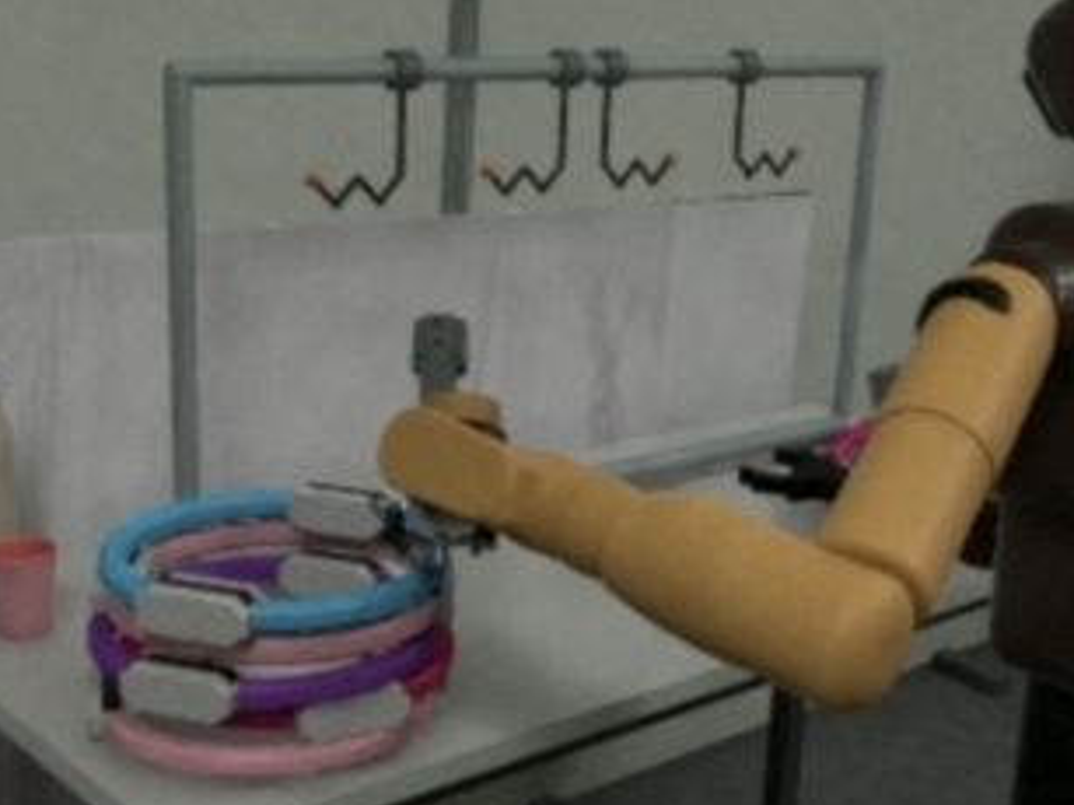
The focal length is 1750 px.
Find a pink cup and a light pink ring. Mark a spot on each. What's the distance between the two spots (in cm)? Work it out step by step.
Pink cup: at (15, 593), depth: about 155.9 cm
Light pink ring: at (113, 722), depth: about 138.1 cm
Gap across the image: about 17.5 cm
Depth gap = 155.9 - 138.1 = 17.8 cm
Total distance = sqrt(gap across the image^2 + depth gap^2) = sqrt(17.5^2 + 17.8^2) = 25.0 cm
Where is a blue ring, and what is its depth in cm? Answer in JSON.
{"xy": [246, 607], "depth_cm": 130.9}
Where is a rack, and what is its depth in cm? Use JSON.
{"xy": [575, 71], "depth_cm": 182.8}
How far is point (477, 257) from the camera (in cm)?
211.0
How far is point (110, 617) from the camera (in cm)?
138.5
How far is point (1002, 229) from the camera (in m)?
1.330
